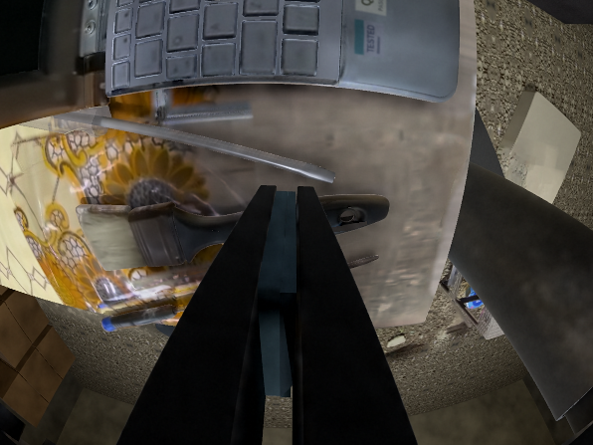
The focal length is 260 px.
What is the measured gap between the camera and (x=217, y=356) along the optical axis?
0.068 ft

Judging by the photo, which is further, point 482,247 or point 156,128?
point 482,247

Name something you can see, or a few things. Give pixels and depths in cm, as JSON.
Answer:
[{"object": "grey laptop keyboard", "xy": [252, 48], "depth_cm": 9.1}, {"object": "paintbrush", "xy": [111, 224], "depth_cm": 14.1}, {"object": "clear handled screwdriver", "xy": [100, 117], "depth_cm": 10.9}]

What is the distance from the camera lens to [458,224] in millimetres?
299

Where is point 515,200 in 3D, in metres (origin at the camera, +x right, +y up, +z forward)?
(0.253, 0.024, 0.230)

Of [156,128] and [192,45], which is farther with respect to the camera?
[156,128]

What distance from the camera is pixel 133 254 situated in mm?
150

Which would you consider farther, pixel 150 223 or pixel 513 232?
pixel 513 232

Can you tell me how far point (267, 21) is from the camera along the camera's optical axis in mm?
86

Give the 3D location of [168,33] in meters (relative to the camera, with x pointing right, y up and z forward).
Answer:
(-0.055, 0.082, 0.084)

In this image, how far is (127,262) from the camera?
15.3 cm

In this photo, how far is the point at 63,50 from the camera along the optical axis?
2.79 inches

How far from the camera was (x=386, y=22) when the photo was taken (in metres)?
0.09

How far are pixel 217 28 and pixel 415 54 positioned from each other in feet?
0.28

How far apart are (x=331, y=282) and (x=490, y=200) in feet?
1.07

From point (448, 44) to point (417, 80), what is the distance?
1.05 inches

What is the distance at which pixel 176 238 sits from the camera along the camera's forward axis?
0.473 ft
